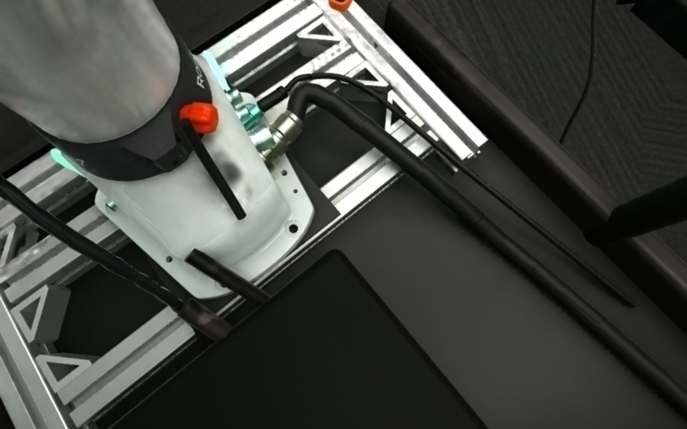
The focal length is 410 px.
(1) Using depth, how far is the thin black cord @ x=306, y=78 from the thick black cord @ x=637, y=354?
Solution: Approximately 40.4 centimeters.
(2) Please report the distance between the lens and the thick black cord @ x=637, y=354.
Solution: Around 37.7 centimeters.
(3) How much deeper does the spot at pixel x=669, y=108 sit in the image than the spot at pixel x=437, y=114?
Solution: Approximately 91.3 centimeters.
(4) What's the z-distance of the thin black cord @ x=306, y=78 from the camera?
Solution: Around 40.5 centimeters.
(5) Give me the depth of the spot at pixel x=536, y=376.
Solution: About 39.2 centimeters.
